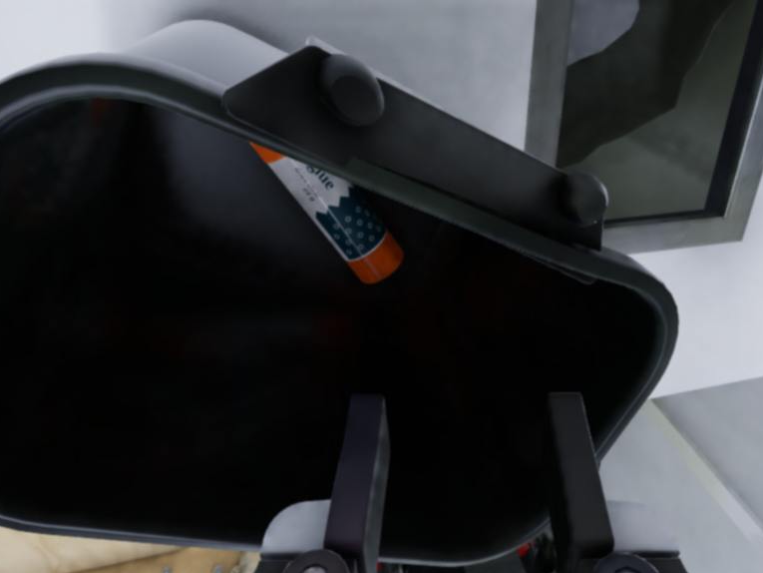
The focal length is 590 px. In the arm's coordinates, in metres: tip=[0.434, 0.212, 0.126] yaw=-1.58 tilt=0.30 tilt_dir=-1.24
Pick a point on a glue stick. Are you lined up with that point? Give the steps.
Glue stick: pixel (344, 211)
Going straight down, the gripper lands at: (356, 165)
Offset right in the image ≈ -0.011 m
Offset up in the image ≈ -0.012 m
Image right, in the arm's axes = (cos(yaw), sin(yaw)) = (cos(-1.58), sin(-1.58)) = (-0.009, -1.000)
Image up, in the arm's axes = (-sin(yaw), cos(yaw)) = (1.000, -0.009)
Move = offset right · image right + offset up · image up = -0.011 · (-0.009, -1.000) + (-0.012) · (1.000, -0.009) = (-0.012, 0.011) m
Target = tip + move = (0.434, 0.212) + (-0.012, 0.011) = (0.422, 0.223) m
Length of the move = √((-0.012)² + 0.011²) = 0.016 m
Lined up (within 0.02 m)? 0.016 < 0.02, so yes
